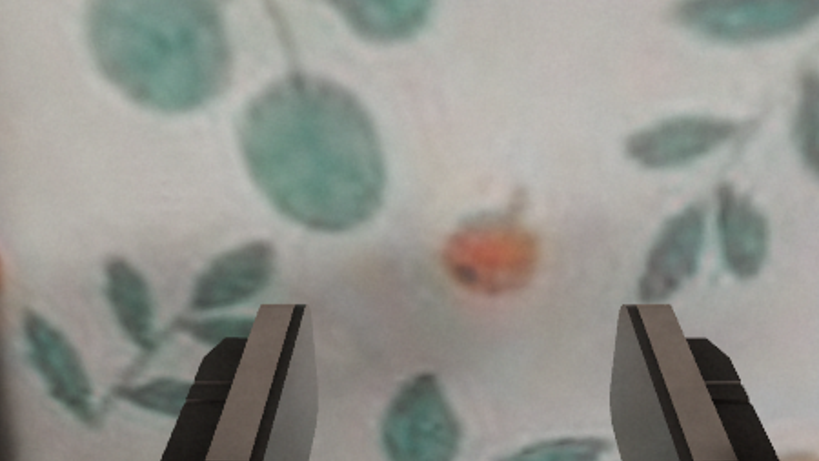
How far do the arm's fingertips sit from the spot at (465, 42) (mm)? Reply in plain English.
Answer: 76 mm in a straight line.
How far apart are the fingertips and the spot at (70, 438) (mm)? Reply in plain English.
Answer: I'd put it at 146 mm.
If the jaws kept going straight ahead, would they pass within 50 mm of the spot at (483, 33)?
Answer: Yes.
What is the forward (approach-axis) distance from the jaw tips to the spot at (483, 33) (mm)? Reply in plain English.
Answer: Roughly 70 mm ahead of the tips.
